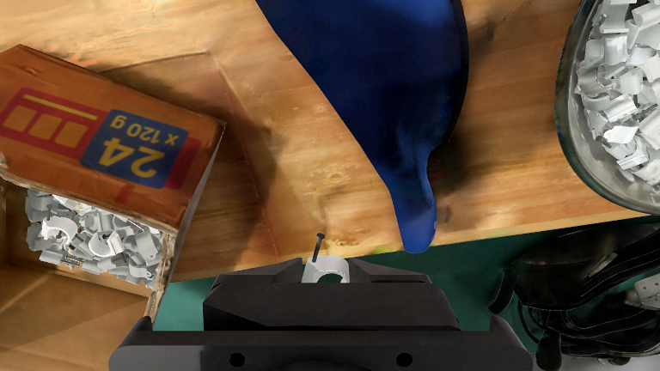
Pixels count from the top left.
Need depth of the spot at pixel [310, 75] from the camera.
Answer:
28.8 centimetres
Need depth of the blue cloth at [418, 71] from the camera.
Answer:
28.1 centimetres
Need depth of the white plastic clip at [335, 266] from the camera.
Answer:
19.4 centimetres
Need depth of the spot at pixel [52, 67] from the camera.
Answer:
27.4 centimetres
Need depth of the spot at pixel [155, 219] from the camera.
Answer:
21.4 centimetres
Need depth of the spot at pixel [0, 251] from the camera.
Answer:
37.3 centimetres
